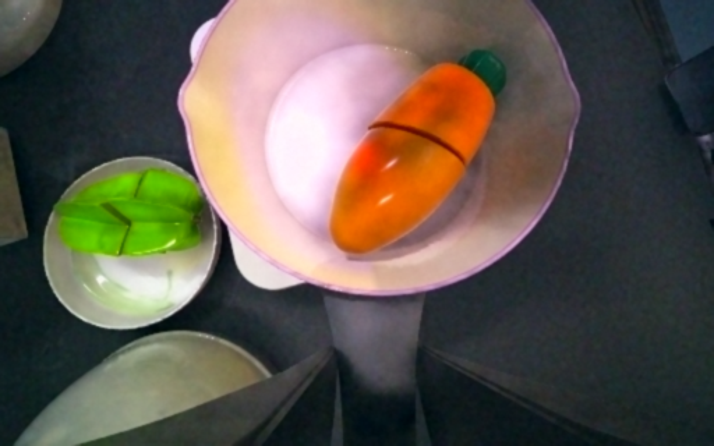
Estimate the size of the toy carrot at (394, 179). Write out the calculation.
Real span ≈ 4.3 cm
Opposite edges: (342, 250), (426, 138)
Apparent span = √((426 − 342)² + (250 − 138)²) = 140 px
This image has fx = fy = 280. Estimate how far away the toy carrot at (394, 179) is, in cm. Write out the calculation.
Distance from the camera = focal length × real span / apparent span = 280 × 4.3 / 140 = 8.6 cm
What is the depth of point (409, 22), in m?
0.110
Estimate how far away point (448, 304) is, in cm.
17.0
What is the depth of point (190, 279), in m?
0.167
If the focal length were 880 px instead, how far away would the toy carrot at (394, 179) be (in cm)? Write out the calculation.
Distance from the camera = focal length × real span / apparent span = 880 × 4.3 / 140 = 27.0 cm
